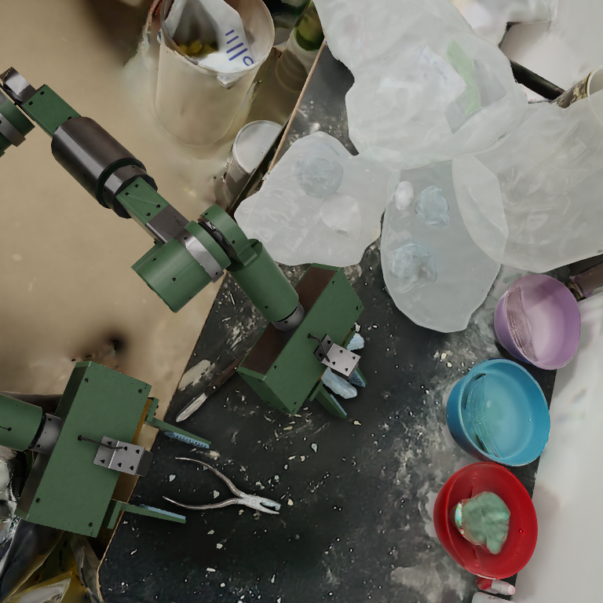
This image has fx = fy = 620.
camera range to the pliers at (251, 502):
70.7 cm
camera-to-purple bowl at (546, 328) distance:
87.4 cm
the blue bowl at (505, 396)–the pliers at (251, 502) distance:
36.8 cm
camera proximity point (178, 601) vs the blue bowl at (505, 396):
point (178, 601)
